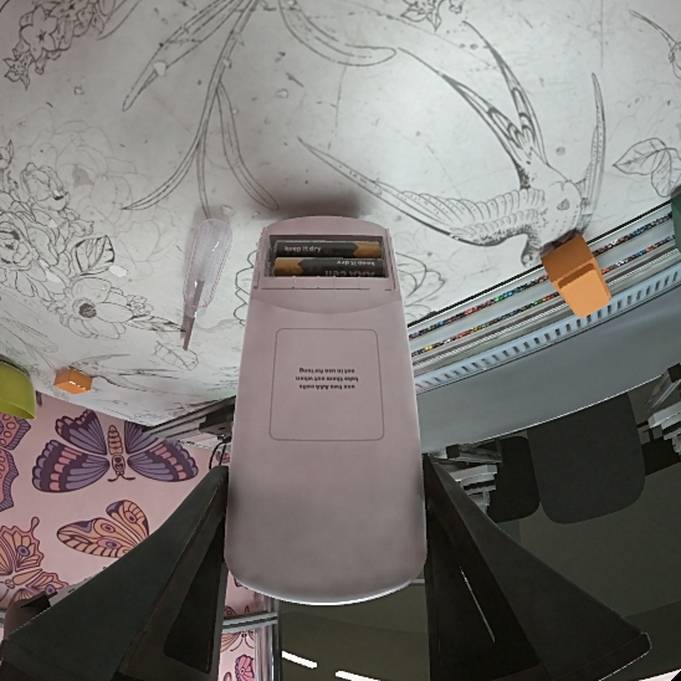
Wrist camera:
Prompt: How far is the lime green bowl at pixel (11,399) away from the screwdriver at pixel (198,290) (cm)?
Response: 32.1

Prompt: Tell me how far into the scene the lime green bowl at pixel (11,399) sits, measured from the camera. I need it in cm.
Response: 26.0

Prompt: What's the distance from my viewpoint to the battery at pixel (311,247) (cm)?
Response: 13.5

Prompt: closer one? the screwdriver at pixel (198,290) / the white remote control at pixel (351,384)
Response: white remote control

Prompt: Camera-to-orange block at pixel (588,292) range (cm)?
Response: 18.0

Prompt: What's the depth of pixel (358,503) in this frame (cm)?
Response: 8.6

